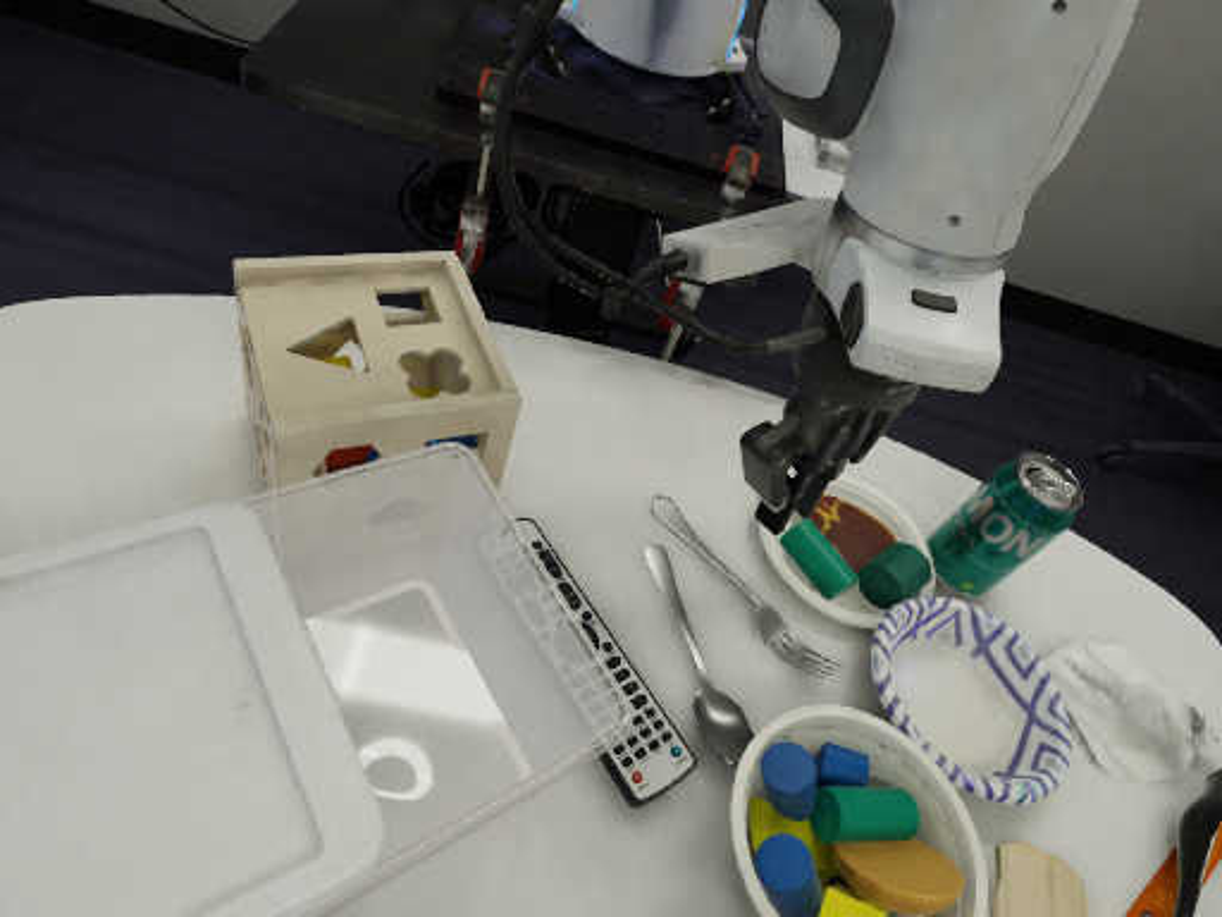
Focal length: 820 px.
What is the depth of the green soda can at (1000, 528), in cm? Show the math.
True span: about 12.9 cm
Endpoints: (945, 584), (1064, 465)
Apparent span = sqrt((1064 - 945)^2 + (584 - 465)^2) = 168 px
Depth = focal length * true span / apparent span = 820 * 12.9 / 168 = 63.0 cm
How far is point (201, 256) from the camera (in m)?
1.741
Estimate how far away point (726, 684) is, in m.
0.565
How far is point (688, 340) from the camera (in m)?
1.867
